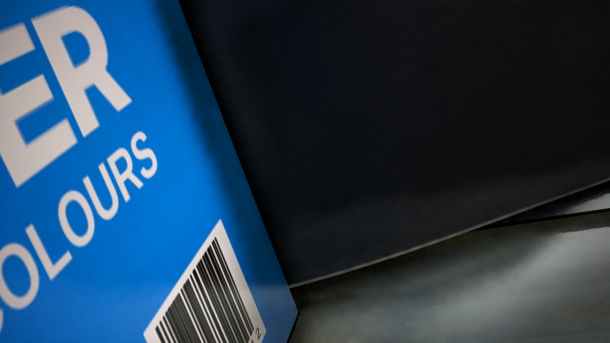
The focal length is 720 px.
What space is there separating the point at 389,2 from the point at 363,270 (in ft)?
0.237

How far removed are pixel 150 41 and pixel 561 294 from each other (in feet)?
0.337

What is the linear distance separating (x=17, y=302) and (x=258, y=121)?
8.3 centimetres

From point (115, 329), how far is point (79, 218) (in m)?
0.017

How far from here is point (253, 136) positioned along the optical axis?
16.1cm

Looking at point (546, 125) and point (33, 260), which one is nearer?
point (33, 260)

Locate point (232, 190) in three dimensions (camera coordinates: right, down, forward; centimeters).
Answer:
(-1.5, 0.4, 15.3)

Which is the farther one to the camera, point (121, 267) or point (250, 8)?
point (250, 8)

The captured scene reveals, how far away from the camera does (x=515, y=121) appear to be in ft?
0.549

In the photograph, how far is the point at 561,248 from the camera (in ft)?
0.560

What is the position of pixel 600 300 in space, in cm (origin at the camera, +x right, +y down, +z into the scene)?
(6.4, 2.8, 15.5)

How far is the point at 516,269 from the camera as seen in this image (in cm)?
16.9

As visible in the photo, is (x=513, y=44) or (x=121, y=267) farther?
(x=513, y=44)

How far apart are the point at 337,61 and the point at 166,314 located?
0.068 m

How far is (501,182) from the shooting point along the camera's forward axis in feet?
0.564

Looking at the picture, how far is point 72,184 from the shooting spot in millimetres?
101

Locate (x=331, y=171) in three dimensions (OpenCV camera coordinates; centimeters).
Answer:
(0.6, 0.0, 16.5)

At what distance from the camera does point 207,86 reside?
5.98 inches

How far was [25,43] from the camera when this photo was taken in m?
0.097

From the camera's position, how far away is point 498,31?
0.159 meters
